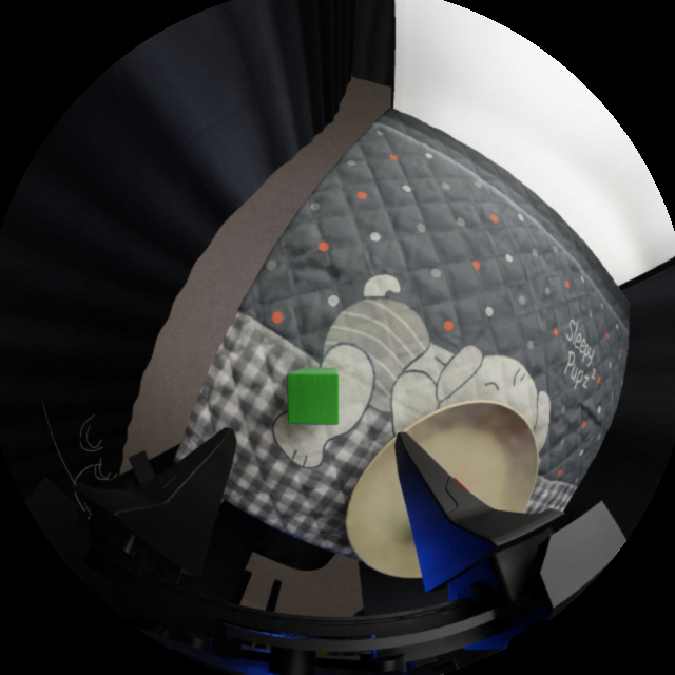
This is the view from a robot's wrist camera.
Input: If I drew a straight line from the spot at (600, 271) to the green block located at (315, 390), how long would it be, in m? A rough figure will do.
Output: 0.44 m.
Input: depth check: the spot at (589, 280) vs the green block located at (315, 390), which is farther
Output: The spot at (589, 280).
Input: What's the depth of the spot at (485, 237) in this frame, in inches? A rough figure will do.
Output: 8 in.
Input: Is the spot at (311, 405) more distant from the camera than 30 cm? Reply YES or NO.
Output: NO.
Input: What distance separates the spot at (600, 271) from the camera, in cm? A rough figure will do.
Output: 20 cm.
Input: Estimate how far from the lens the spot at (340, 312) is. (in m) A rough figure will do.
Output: 0.20 m.
